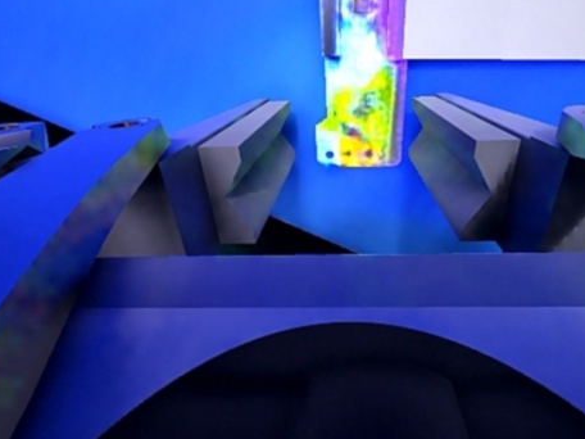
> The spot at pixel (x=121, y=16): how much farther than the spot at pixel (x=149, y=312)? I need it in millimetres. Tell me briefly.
My estimate is 86 mm.
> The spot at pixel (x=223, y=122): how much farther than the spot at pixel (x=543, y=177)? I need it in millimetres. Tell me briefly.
My estimate is 31 mm.
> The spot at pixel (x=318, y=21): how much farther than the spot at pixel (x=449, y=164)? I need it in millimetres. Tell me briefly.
My estimate is 25 mm.
